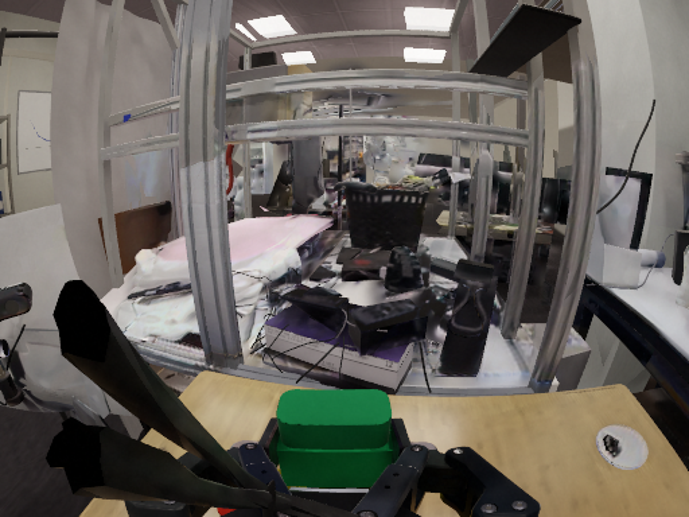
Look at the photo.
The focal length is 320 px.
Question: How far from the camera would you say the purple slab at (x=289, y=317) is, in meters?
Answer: 0.639 m.

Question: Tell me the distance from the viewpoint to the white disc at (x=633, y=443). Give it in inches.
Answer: 10.3 in.

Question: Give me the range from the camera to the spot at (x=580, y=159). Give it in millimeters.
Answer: 373 mm.

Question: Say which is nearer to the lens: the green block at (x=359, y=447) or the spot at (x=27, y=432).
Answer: The green block at (x=359, y=447).

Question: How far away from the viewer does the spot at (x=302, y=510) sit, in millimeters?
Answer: 48 mm.

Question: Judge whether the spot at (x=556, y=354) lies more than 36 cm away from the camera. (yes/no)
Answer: Yes.

